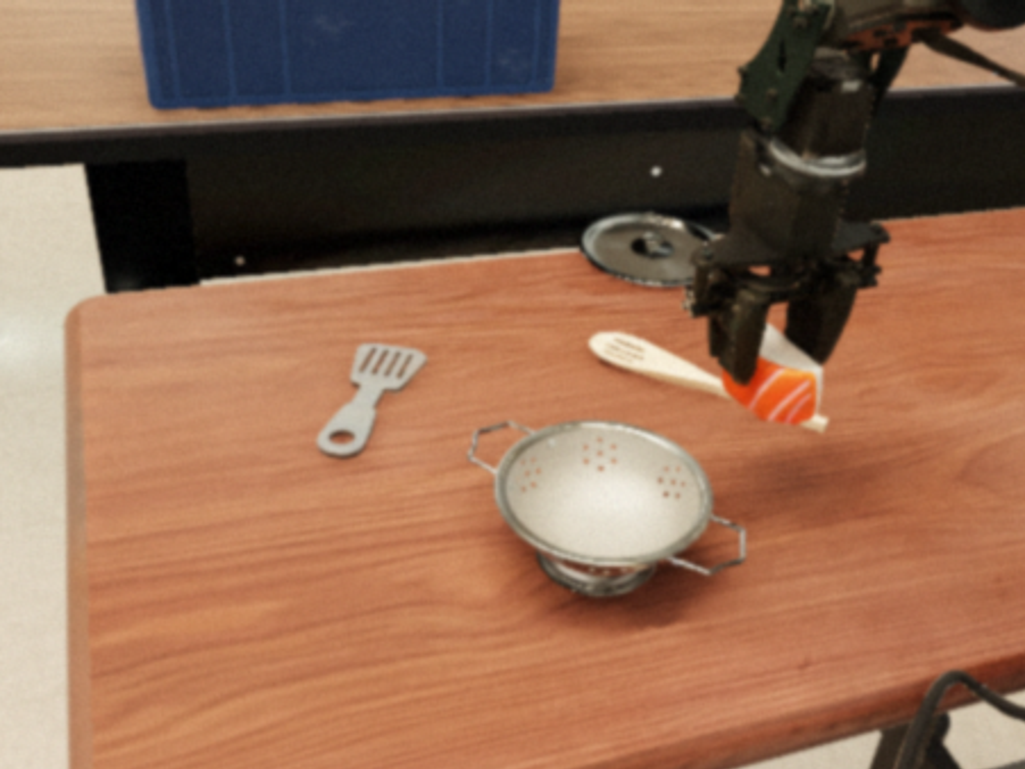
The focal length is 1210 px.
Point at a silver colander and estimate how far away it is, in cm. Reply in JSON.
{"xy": [621, 531], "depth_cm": 55.7}
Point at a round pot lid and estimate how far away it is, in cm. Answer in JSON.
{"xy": [612, 249], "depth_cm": 79.3}
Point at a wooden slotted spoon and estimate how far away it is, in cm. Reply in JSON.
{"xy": [657, 360], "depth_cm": 68.7}
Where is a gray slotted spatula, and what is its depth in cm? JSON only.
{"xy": [348, 419], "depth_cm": 61.3}
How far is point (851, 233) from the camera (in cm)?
54.1
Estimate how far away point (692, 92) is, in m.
0.777
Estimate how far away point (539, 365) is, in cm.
67.8
